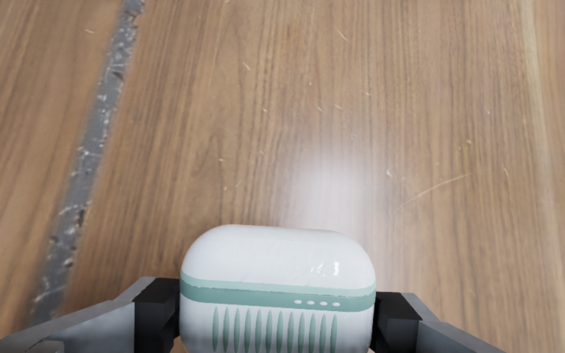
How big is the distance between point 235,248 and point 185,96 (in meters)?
0.167

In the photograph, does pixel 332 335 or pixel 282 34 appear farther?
pixel 282 34

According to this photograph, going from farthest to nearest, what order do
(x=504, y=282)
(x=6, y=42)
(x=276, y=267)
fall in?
(x=6, y=42) > (x=504, y=282) > (x=276, y=267)

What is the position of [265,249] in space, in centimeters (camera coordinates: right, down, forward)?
(-0.5, 2.1, 7.1)

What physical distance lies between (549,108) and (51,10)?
431 millimetres

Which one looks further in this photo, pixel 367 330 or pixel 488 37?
pixel 488 37

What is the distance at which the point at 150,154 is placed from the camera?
0.189 meters

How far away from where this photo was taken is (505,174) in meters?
0.199

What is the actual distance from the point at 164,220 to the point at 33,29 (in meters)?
0.198

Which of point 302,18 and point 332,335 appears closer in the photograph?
point 332,335

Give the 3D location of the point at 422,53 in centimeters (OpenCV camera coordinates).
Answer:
(12.3, -10.8, 22.0)

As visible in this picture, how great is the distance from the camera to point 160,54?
208 mm

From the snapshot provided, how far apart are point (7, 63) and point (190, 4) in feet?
0.500

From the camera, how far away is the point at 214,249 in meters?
0.071

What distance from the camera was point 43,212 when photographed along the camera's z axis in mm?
177

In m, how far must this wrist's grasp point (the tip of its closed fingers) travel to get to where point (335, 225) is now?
0.104

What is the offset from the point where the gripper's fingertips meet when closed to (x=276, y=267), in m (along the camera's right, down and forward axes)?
(0.001, -0.019, -0.019)

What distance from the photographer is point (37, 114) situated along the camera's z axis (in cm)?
19.2

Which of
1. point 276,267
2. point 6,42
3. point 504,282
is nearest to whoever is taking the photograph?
point 276,267

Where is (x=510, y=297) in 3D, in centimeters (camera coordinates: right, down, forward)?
(16.2, 8.6, 17.9)

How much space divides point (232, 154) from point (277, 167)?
0.036 metres

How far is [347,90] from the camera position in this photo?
209mm

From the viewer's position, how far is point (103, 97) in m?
0.197

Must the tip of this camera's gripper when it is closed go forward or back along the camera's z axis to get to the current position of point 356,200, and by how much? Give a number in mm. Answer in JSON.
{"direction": "forward", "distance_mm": 100}

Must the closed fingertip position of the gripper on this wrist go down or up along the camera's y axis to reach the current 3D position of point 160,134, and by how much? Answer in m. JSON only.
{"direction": "up", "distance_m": 0.076}

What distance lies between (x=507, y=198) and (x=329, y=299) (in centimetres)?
20.5

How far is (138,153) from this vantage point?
7.44 inches
